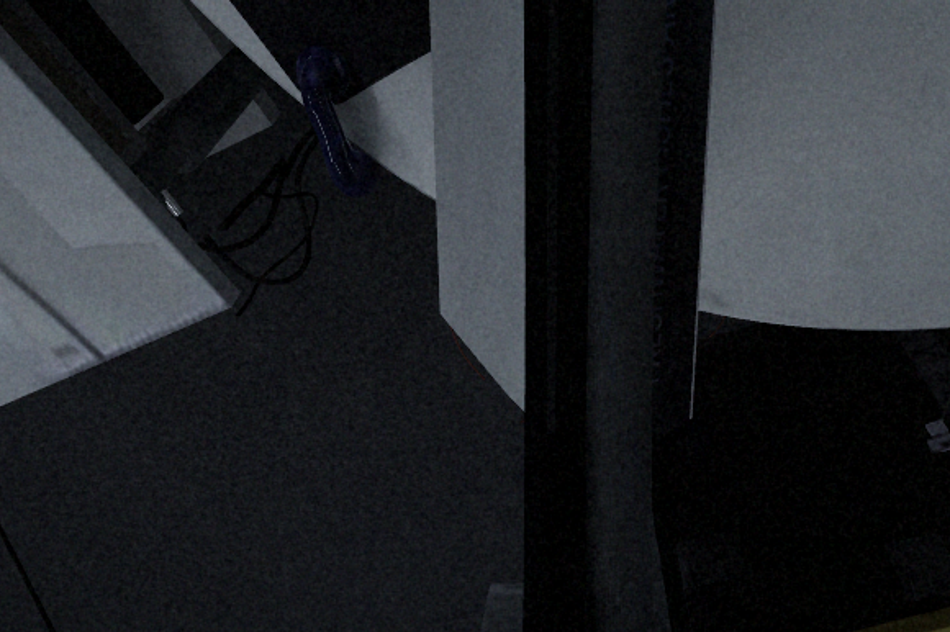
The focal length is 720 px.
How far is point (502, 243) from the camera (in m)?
0.250
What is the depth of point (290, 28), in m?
0.413
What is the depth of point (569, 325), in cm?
21.1
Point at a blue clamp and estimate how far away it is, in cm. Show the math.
Pixel: (344, 171)
Opposite edges: (312, 44), (363, 197)
Size in the image = √((363 − 312)² + (197 − 44)²) = 161 px
True size ≈ 9.2 cm
Depth = focal length × true size / size in the image = 720 × 9.2 / 161 = 41.1 cm
